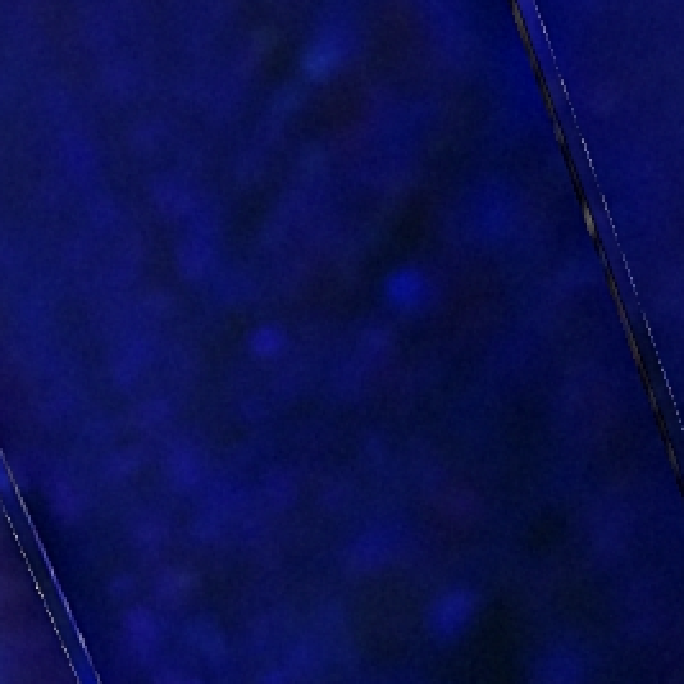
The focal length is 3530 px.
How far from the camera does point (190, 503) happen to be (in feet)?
1.92

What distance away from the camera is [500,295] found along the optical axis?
582 millimetres

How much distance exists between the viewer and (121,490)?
58.1 cm

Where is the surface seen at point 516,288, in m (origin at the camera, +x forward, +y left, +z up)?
(0.582, -0.029, 0.009)

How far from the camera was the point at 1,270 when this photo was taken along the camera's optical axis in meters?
0.56

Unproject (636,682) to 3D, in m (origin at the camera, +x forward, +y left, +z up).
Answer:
(0.611, -0.051, -0.059)

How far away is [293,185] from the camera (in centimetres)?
56.9

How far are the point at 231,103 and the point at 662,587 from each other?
0.12 meters

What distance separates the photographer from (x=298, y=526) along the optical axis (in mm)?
589

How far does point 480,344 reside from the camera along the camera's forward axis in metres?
0.58

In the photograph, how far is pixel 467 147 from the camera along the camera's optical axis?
22.53 inches

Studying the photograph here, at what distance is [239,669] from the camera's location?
596 mm

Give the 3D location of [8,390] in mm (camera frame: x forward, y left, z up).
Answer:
(571, 54, -8)

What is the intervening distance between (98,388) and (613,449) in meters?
0.09
